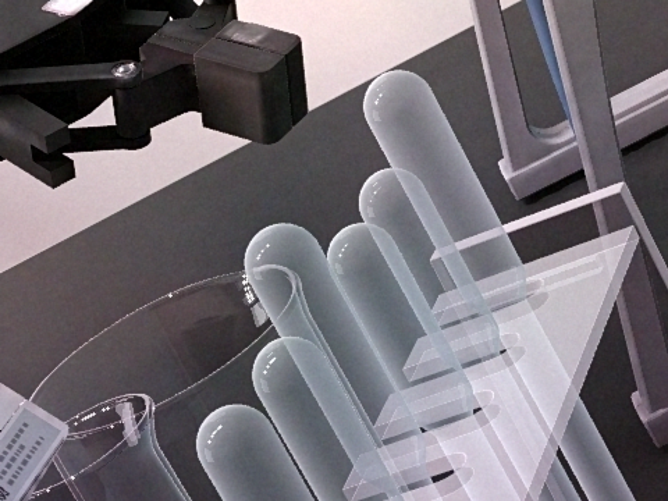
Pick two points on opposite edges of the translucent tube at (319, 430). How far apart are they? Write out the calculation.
True size ≈ 1.3 cm
Edge pixels: (289, 448), (354, 411)
Apparent size = √((354 − 289)² + (448 − 411)²) = 75 px
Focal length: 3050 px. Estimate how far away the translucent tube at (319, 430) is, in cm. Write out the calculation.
Depth = focal length × true size ÷ apparent size = 3050 × 1.3 ÷ 75 = 52.9 cm
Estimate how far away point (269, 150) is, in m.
1.484
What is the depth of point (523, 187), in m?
1.231
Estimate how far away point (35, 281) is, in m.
1.476
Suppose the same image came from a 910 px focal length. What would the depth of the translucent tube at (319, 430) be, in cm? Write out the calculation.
Depth = focal length × true size ÷ apparent size = 910 × 1.3 ÷ 75 = 15.8 cm
